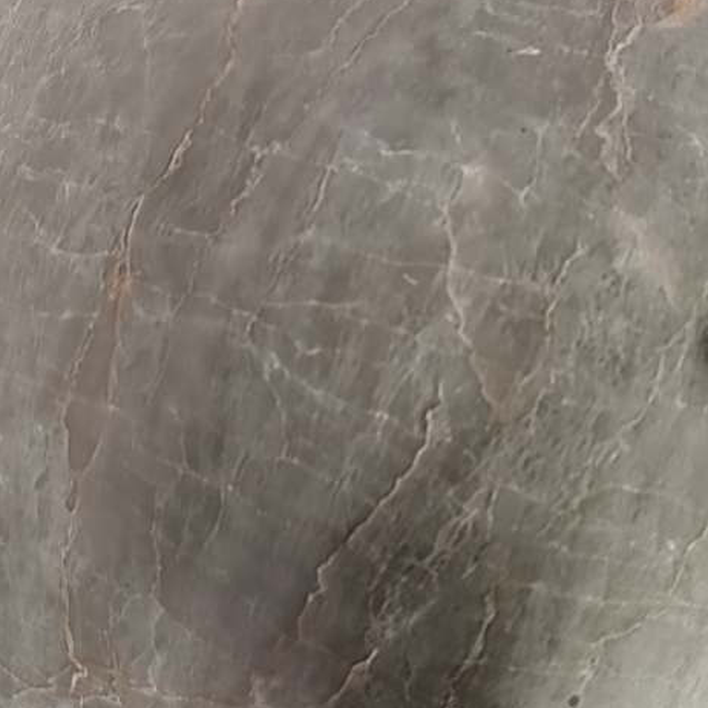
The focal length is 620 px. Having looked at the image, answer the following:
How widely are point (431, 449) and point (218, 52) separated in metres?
0.132

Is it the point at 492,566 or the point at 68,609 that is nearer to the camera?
the point at 492,566

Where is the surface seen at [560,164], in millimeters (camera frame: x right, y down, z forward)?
(50, -47, 142)

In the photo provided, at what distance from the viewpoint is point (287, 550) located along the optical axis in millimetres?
156

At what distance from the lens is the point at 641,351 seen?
134 millimetres

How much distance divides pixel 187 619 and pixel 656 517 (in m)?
0.129

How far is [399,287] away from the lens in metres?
0.151

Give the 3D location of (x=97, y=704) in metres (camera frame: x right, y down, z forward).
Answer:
(-0.089, 0.115, 0.172)

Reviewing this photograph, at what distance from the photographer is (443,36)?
0.152m

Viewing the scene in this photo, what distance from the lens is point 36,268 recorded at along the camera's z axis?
0.186 meters

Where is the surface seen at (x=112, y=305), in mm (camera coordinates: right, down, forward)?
(-72, -14, 176)

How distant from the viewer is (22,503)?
0.183m

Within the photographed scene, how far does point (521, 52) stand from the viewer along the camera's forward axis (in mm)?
146

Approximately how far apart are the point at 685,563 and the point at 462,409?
0.220 feet

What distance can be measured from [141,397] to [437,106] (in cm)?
11.4

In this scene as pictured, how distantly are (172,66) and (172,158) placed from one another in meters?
0.033

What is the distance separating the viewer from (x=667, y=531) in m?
0.129

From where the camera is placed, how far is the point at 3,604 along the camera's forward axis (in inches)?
7.30

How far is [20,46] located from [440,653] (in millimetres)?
255

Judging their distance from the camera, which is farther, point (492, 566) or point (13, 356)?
point (13, 356)
